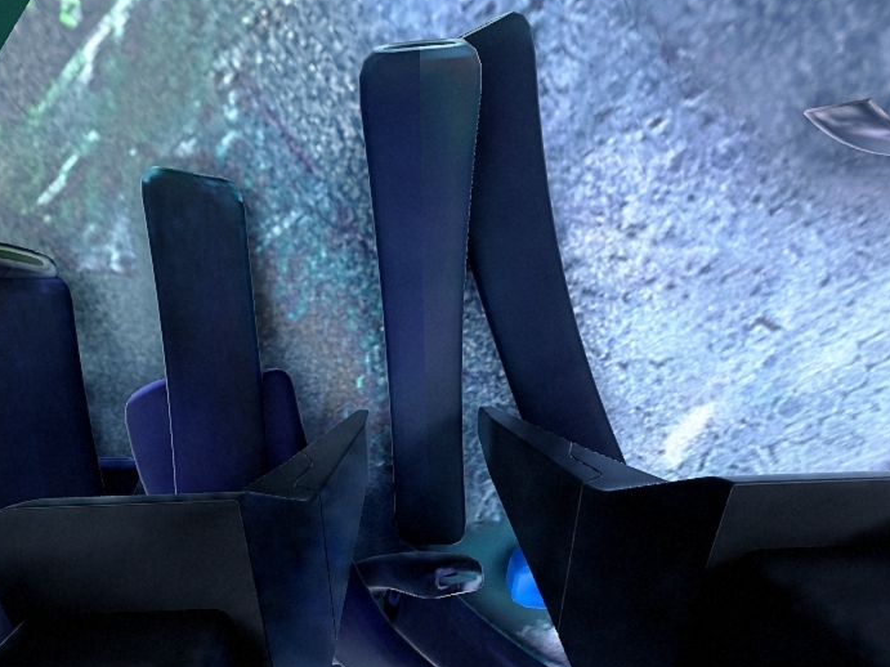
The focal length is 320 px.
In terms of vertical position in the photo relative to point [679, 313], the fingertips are further down.
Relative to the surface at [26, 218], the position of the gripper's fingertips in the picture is lower.
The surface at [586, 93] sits 10.8 centimetres from the gripper's fingertips.
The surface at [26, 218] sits 14.6 centimetres from the gripper's fingertips.
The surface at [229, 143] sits 10.6 centimetres from the gripper's fingertips.
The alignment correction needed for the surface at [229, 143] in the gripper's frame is 5.9 centimetres to the left and 8.7 centimetres up.
